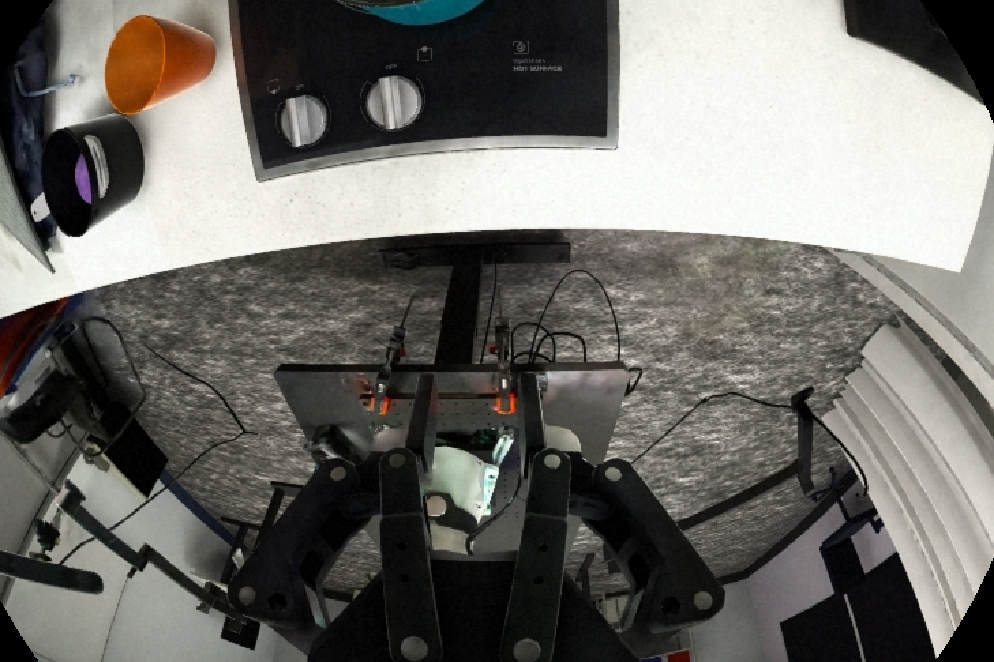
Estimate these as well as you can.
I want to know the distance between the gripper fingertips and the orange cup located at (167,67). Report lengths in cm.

29.8cm.

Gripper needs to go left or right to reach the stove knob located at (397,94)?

Left.

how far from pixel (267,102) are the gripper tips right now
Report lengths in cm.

28.2cm.

